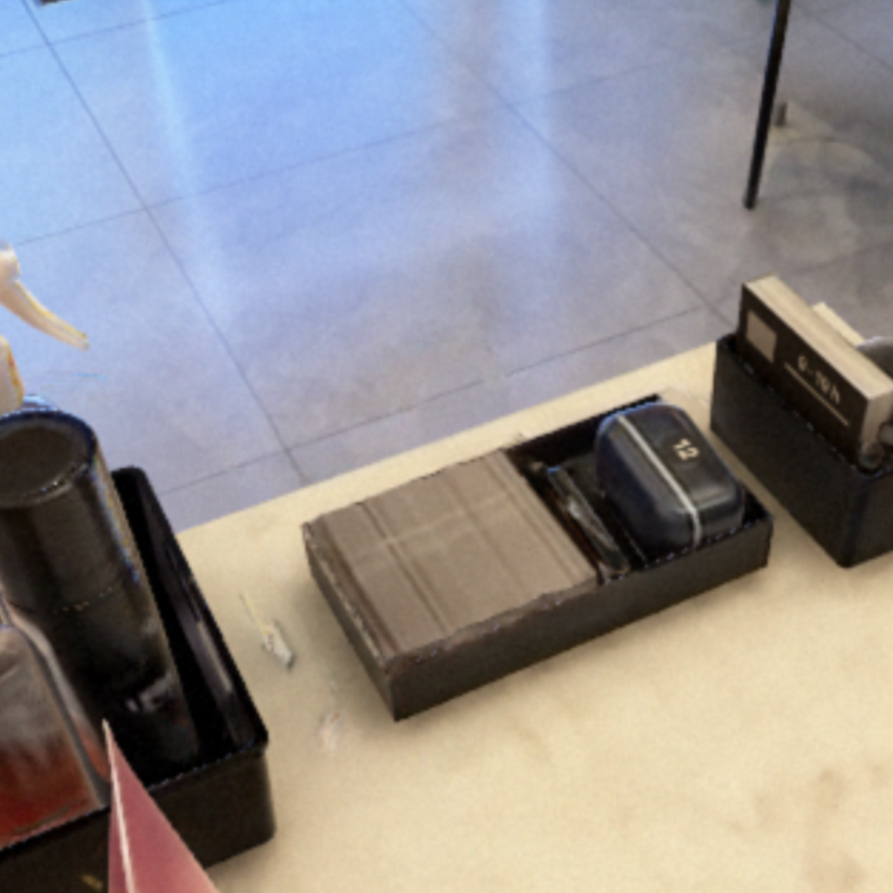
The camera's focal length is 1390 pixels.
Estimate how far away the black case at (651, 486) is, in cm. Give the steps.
True span: about 5.1 cm
Edge pixels: (612, 513), (713, 446)
Apparent span = sqrt((713 - 612)^2 + (513 - 446)^2) = 121 px
Distance from the camera = focal length * true span / apparent span = 1390 * 5.1 / 121 = 58.6 cm
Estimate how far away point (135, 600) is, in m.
0.44
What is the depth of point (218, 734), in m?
0.54
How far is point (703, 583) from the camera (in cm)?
57.5
